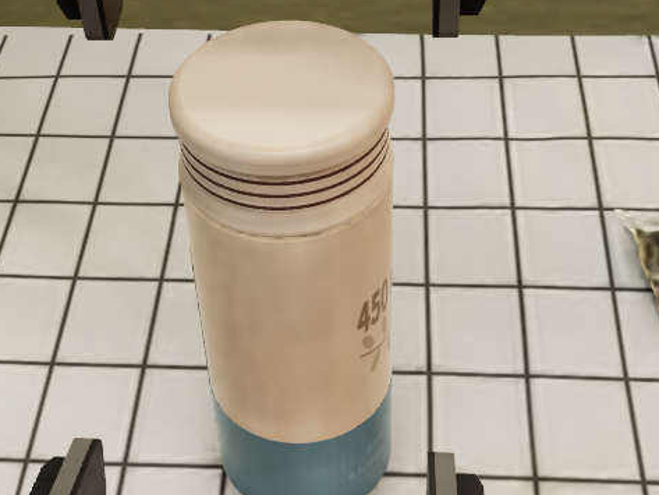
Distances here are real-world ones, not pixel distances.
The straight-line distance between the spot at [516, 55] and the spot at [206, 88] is 327 millimetres.
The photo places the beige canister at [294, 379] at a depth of 395 millimetres.
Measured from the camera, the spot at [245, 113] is 342 millimetres away.
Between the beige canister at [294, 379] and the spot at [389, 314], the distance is 39 millimetres.
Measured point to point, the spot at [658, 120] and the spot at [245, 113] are 319 millimetres apart.
